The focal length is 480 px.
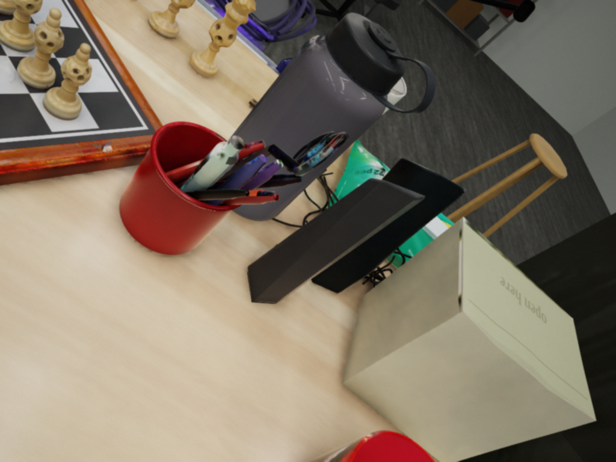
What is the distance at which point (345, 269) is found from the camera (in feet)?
1.610

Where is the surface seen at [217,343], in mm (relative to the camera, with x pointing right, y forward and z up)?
(-74, 395, -92)

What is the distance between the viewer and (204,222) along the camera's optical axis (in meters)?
0.377

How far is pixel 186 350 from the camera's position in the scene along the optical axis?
0.374 meters

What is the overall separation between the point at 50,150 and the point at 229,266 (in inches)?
6.88

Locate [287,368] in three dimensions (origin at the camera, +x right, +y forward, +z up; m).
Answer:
(-0.018, 0.425, -0.121)

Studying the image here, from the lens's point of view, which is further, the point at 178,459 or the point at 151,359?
the point at 151,359

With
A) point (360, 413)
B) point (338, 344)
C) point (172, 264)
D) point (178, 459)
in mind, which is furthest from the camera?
point (338, 344)

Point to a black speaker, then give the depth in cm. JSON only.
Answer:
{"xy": [264, 284], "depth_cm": 42.8}

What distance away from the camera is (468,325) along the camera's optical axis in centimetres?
35.6

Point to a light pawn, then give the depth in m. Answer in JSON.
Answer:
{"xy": [59, 98], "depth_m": 0.383}

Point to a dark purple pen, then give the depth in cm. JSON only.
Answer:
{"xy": [251, 170], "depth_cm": 33.5}

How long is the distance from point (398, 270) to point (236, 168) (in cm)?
20.1

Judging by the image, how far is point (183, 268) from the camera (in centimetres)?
41.3

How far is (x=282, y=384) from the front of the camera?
0.413m

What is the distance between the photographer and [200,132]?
402 millimetres

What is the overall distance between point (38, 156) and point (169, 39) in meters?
0.278

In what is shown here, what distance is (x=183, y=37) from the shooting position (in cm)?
59.5

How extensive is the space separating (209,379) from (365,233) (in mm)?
168

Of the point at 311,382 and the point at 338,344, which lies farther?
the point at 338,344

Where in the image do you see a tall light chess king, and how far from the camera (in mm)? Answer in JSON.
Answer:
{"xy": [233, 18], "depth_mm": 522}
